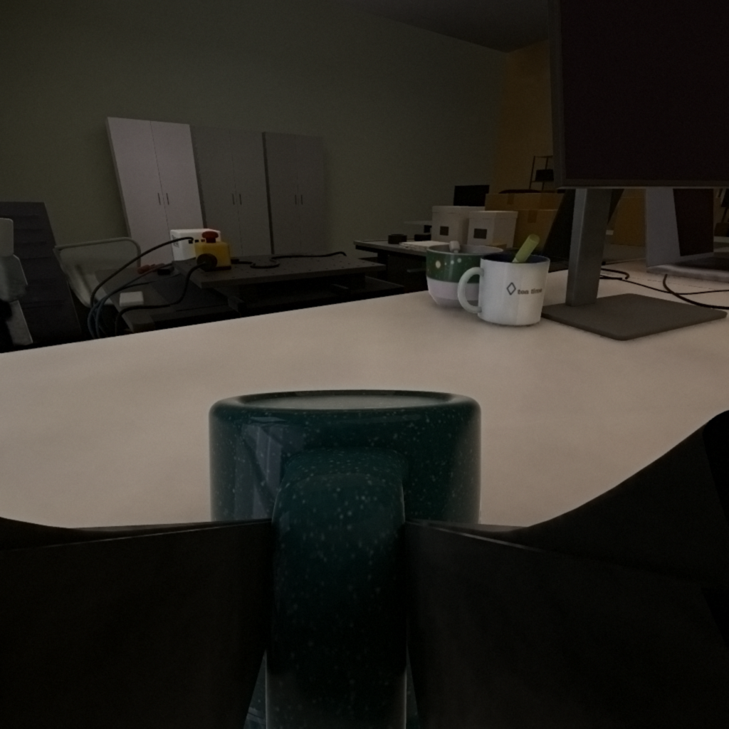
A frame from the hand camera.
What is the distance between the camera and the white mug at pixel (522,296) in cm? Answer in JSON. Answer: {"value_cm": 58.6}
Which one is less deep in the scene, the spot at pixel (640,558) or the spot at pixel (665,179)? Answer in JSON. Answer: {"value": "spot at pixel (640,558)"}
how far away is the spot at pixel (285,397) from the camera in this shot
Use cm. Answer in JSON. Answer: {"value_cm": 17.6}
